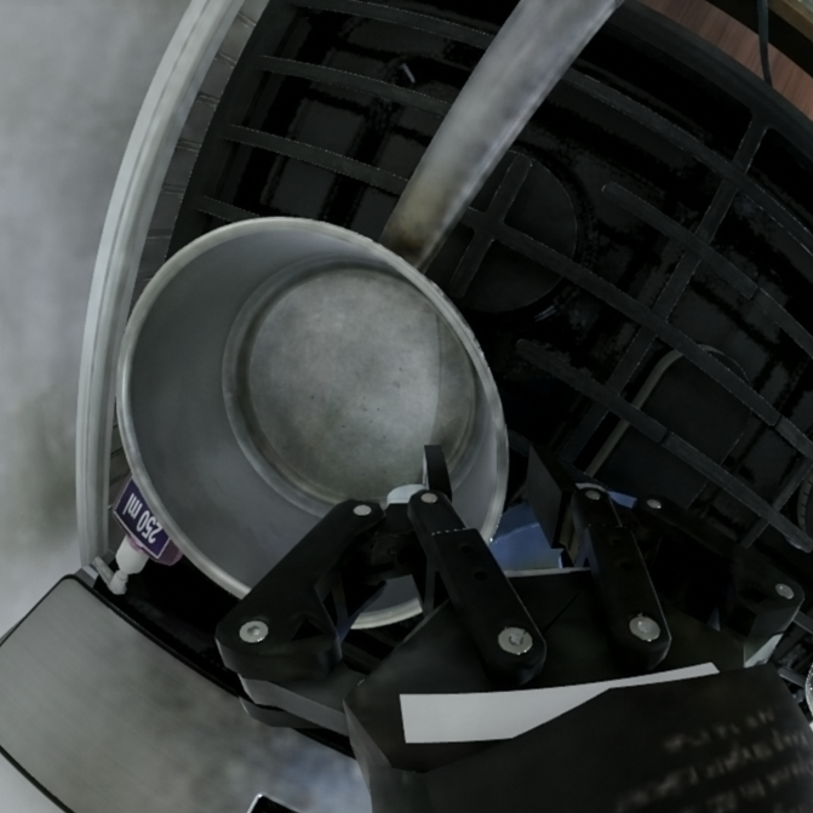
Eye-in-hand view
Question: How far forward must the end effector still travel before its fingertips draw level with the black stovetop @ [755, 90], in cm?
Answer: 5.4 cm

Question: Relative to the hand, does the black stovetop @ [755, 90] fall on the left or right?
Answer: right

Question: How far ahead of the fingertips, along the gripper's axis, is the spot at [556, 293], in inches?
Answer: 5.4 in

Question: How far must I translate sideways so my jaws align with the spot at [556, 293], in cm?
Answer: 7.0 cm right

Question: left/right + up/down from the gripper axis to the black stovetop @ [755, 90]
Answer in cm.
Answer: 16.3 cm right / 20.3 cm up

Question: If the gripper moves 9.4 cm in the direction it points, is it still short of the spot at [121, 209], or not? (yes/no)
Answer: yes

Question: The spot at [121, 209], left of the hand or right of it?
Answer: left

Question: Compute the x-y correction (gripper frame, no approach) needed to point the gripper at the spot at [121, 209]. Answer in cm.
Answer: 25.0 cm left / 14.1 cm up

